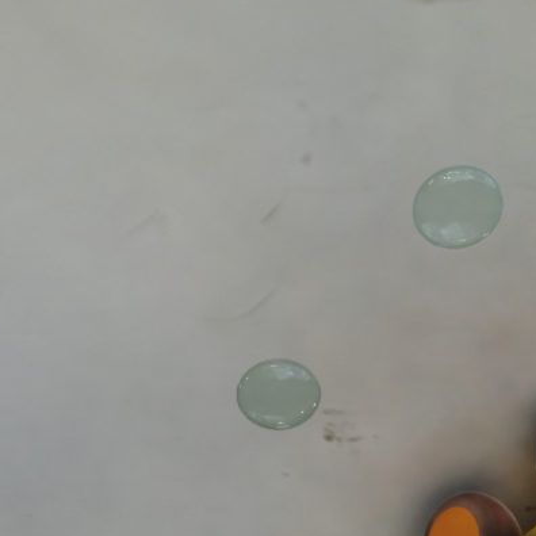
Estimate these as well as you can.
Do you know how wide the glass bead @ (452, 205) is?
About 18 millimeters.
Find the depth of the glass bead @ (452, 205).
130 millimeters from the camera.
